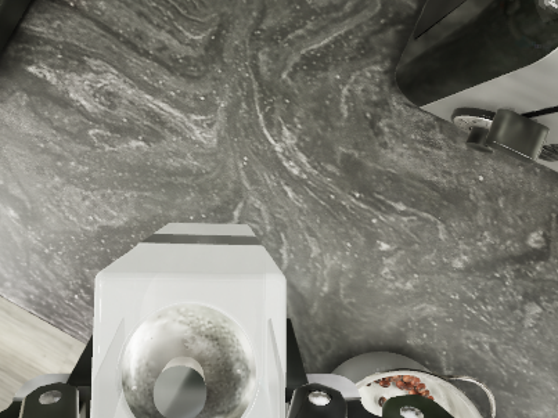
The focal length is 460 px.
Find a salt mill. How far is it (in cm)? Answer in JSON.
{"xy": [234, 292], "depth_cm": 11.0}
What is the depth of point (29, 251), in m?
0.382
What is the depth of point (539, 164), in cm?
38.8
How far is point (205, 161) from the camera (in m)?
0.388
